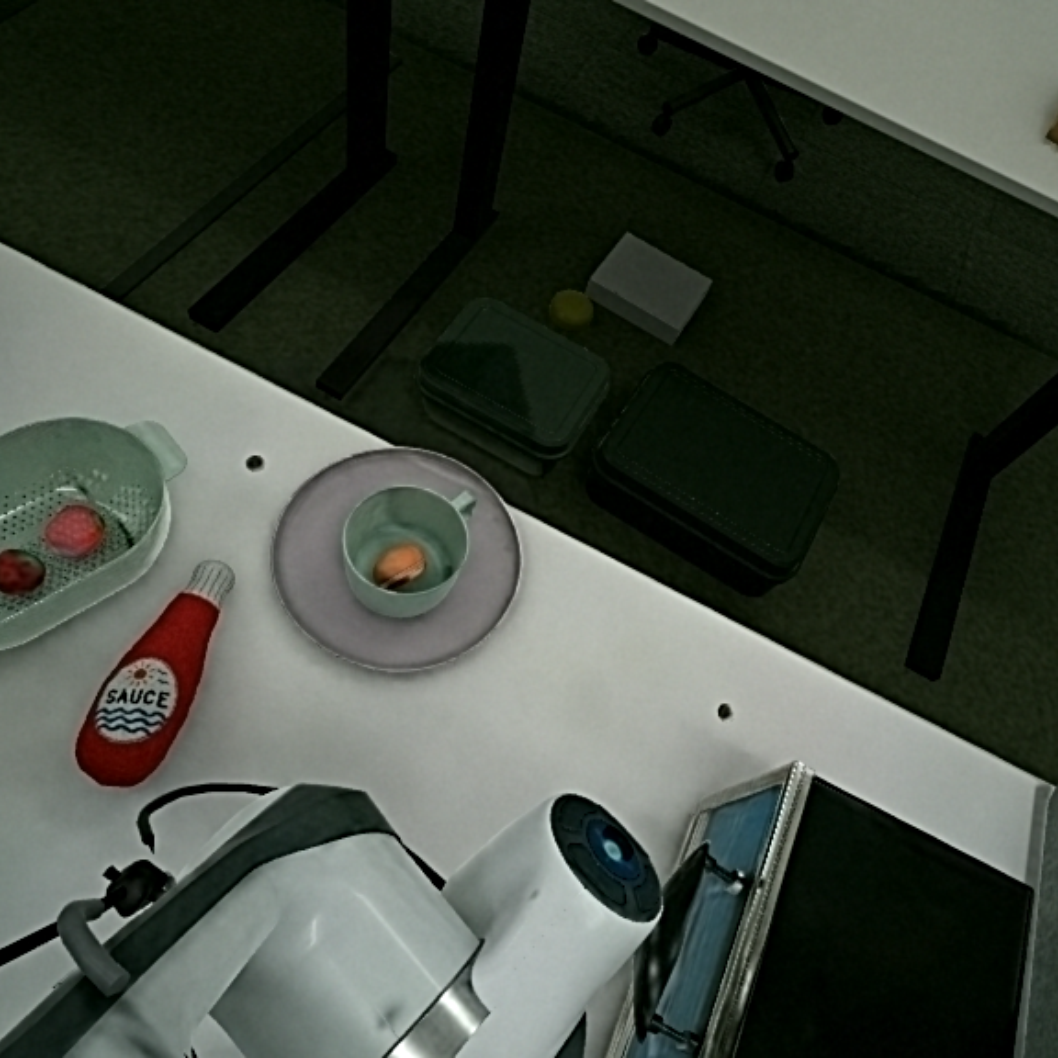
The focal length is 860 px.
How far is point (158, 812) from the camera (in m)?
0.78
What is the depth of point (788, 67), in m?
1.33
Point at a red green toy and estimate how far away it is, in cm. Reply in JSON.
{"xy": [13, 575], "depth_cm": 81.3}
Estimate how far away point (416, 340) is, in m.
1.84
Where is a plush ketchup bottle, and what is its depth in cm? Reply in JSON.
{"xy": [133, 711], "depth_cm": 74.5}
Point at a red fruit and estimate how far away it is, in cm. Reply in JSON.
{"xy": [85, 524], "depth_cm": 84.7}
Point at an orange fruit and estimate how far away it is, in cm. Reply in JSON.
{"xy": [403, 559], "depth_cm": 88.1}
